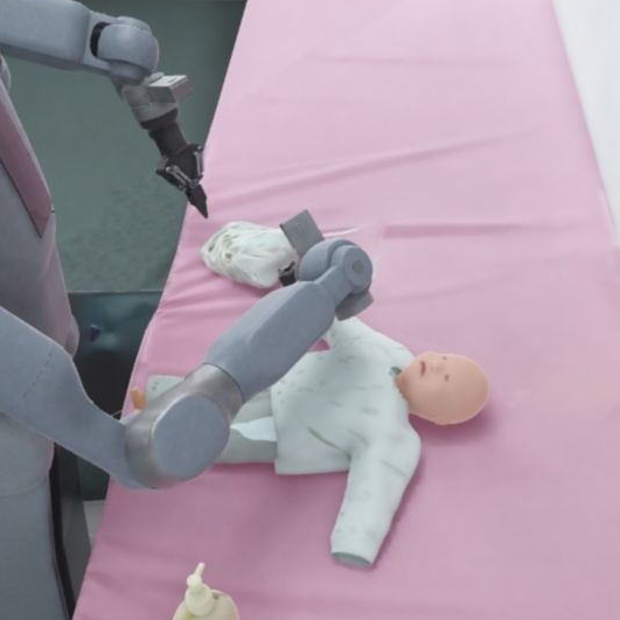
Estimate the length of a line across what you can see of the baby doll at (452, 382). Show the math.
True size ≈ 11.6 cm
Edges: (408, 403), (482, 369)
Size in the image = √((482 − 408)² + (403 − 369)²) = 81 px
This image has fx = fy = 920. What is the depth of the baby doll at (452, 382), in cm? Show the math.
Depth = focal length × true size / size in the image = 920 × 11.6 / 81 = 131.8 cm
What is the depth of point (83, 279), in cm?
274.2
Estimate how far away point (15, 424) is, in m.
1.130
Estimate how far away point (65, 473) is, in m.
1.344
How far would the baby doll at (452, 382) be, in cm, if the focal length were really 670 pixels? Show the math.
Depth = focal length × true size / size in the image = 670 × 11.6 / 81 = 96.0 cm
